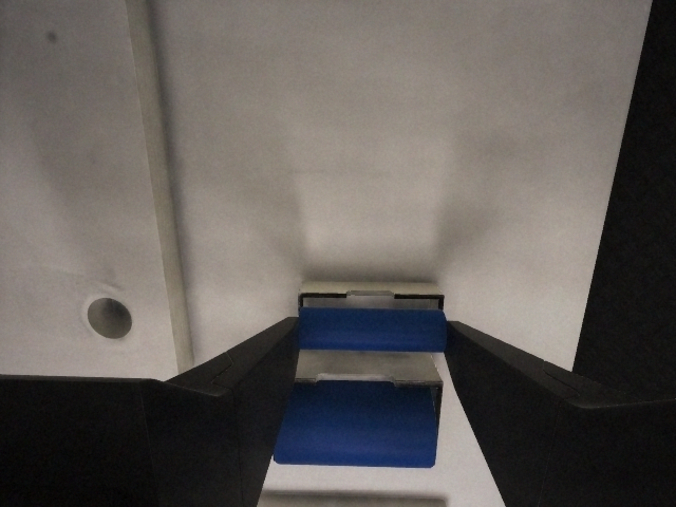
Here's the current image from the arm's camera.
Is the gap between the camera and the thin blue rod at (352, 335) smaller than 210 millimeters? (yes/no)

Yes

Distance of pixel (675, 179) from the lens? Report lengths in mm.

Roughly 124 millimeters

Work out how far the large blue cylinder at (307, 437) is from the camera's viewpoint. Report lengths in mm.

Roughly 112 millimeters

Checking: how far is pixel (387, 446) from my camera right now? Report lengths in mm.

Roughly 111 millimeters

How far into the scene is pixel (327, 499), counting from the camera? Report lengths in mm.

Roughly 159 millimeters

Is the separation between pixel (450, 363) and the camera under 160 millimeters? (yes/no)

Yes

